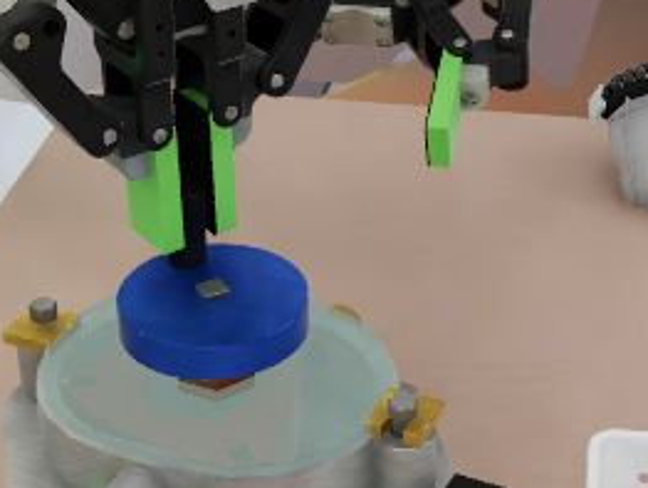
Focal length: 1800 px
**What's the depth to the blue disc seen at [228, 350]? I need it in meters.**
0.576 m.

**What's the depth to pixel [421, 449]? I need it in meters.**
0.586 m.

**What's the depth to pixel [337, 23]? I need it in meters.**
0.743 m.

